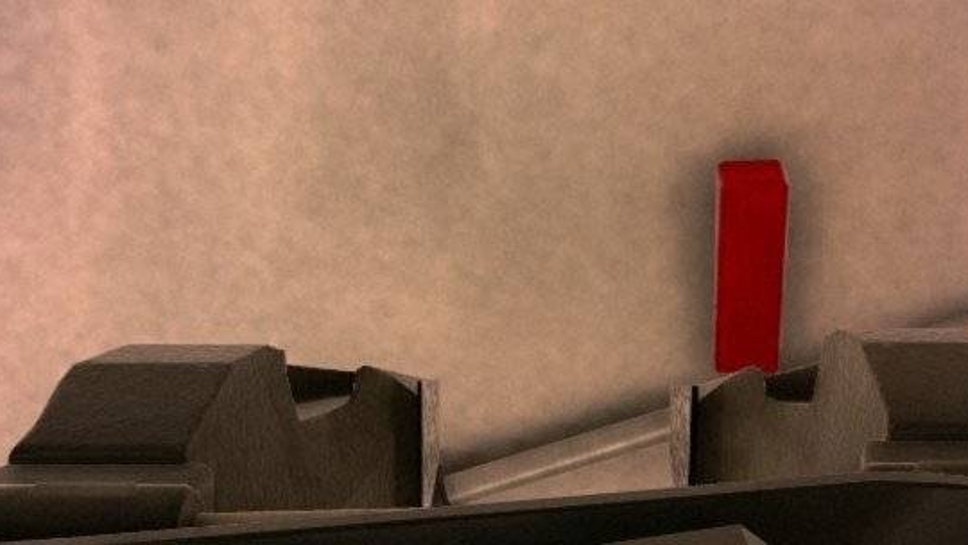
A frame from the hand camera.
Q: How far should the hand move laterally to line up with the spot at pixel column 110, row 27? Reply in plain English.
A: Estimate: 0.08 m left.
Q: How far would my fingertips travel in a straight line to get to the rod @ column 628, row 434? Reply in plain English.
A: I estimate 0.05 m.
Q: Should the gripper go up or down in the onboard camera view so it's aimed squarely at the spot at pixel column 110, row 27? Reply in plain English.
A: Go up to aim at the spot at pixel column 110, row 27.
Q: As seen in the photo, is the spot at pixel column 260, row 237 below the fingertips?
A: No.
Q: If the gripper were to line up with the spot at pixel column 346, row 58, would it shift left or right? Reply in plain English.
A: I'd say left.
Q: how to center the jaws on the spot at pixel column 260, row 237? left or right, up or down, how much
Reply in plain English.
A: 0.05 m left and 0.02 m up to line up with the spot at pixel column 260, row 237.
